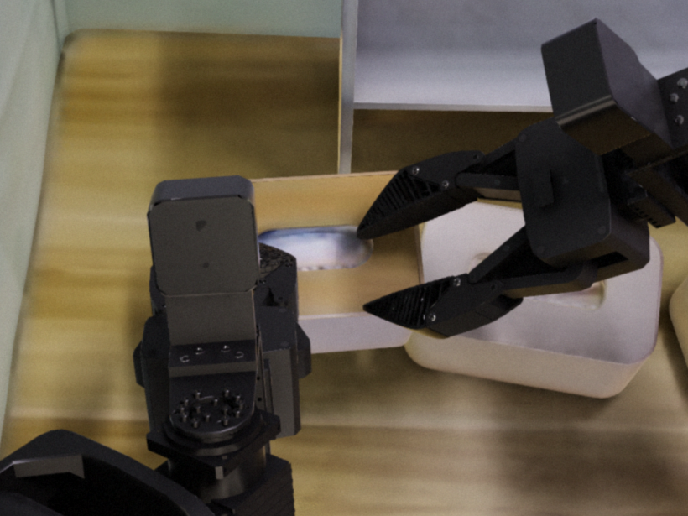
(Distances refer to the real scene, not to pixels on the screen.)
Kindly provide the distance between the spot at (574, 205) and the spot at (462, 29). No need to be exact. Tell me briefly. My estimate is 26 centimetres.
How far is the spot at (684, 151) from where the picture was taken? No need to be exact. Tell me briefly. About 54 centimetres from the camera.
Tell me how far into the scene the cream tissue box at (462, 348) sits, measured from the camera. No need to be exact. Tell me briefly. It's roughly 84 centimetres from the lens.
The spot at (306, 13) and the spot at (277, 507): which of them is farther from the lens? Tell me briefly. The spot at (306, 13) is further.
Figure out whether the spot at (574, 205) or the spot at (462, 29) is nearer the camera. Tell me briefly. The spot at (574, 205), I think.
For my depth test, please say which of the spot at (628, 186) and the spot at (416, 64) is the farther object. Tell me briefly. It's the spot at (416, 64).
